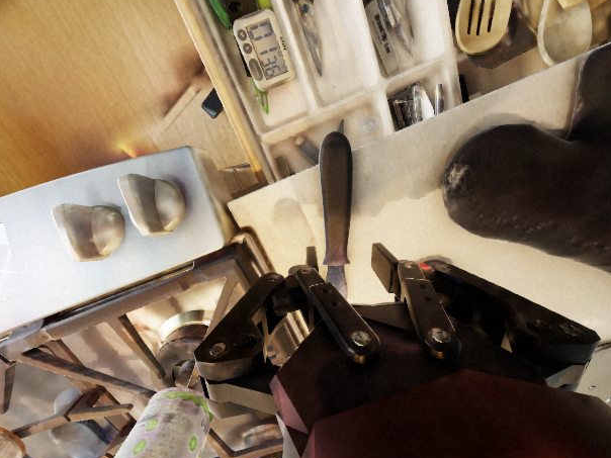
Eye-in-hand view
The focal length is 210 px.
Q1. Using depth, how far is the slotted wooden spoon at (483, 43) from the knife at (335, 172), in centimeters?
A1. Around 27.1 cm, point to point.

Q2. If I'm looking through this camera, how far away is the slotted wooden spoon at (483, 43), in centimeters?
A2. The slotted wooden spoon at (483, 43) sits about 26.2 cm away.

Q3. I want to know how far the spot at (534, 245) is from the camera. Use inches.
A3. The camera is 7.9 in from the spot at (534, 245).

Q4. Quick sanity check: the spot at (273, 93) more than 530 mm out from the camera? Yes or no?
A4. No

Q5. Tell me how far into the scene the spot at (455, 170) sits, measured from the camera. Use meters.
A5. That's 0.187 m.

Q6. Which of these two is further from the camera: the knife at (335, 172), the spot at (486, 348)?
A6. The knife at (335, 172), it's more distant.

